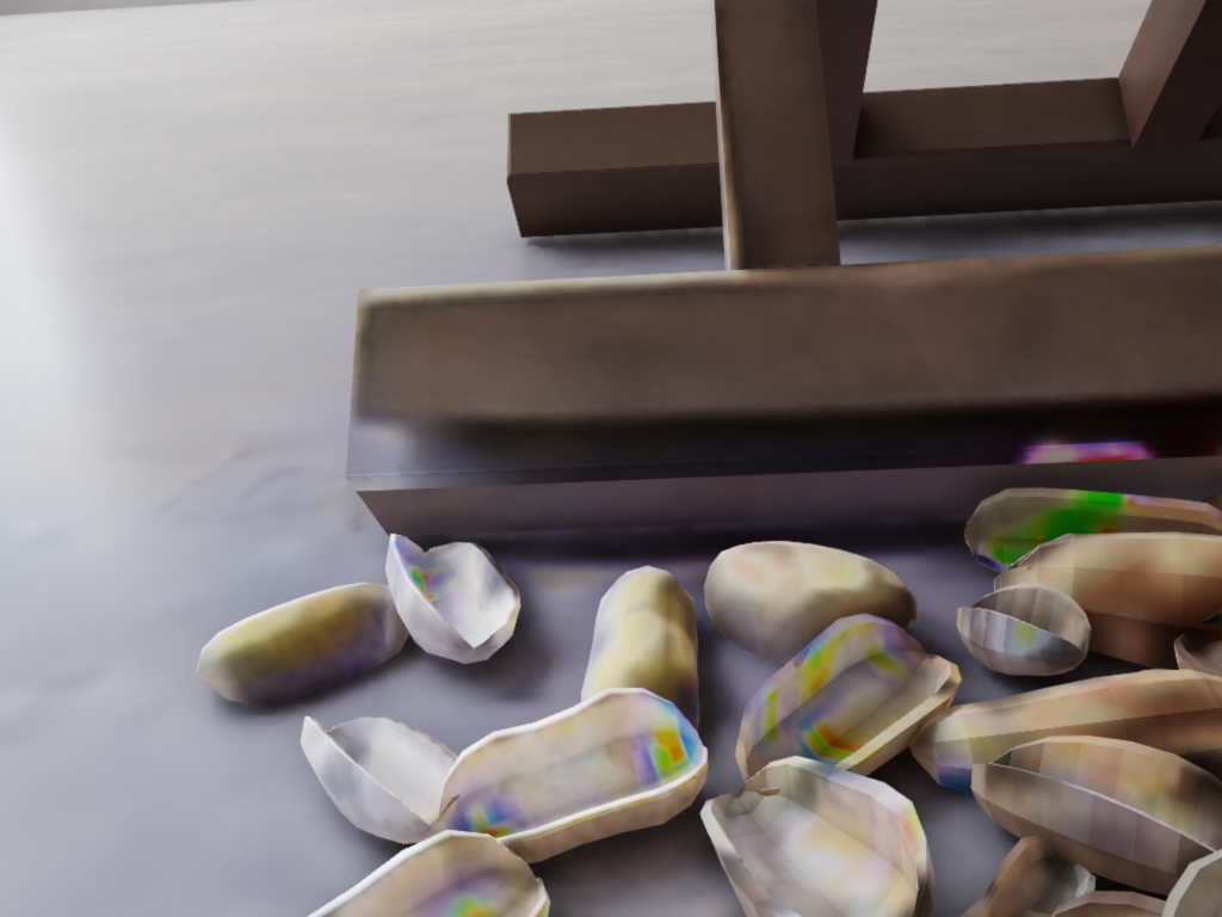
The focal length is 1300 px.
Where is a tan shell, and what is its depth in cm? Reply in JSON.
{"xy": [304, 629], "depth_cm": 18.7}
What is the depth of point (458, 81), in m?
0.93
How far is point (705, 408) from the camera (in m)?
0.21
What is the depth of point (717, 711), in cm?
17.6
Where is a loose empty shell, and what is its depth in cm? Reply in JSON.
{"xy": [500, 781], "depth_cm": 15.5}
